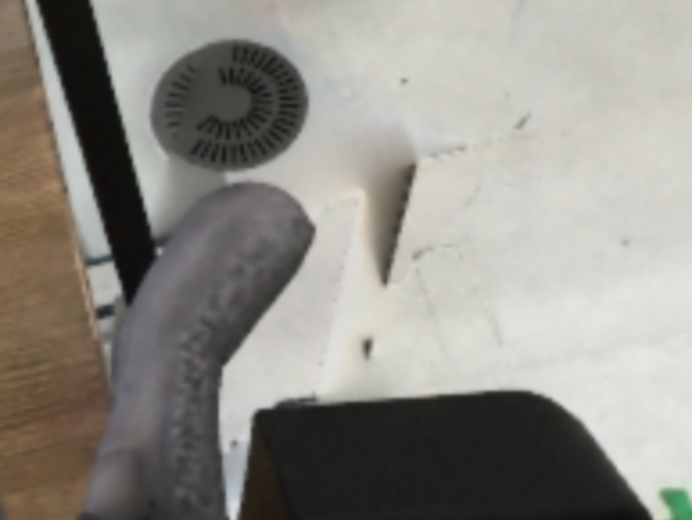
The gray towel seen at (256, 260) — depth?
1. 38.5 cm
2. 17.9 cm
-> 2
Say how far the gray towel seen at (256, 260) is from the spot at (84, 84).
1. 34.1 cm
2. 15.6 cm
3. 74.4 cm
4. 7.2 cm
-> 1
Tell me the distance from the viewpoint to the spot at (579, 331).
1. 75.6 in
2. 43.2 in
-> 2
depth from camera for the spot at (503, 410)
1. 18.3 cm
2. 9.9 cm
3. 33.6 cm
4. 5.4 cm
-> 4
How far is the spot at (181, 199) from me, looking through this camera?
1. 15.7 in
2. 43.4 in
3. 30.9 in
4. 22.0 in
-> 2
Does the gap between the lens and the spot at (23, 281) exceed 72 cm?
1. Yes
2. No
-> 2
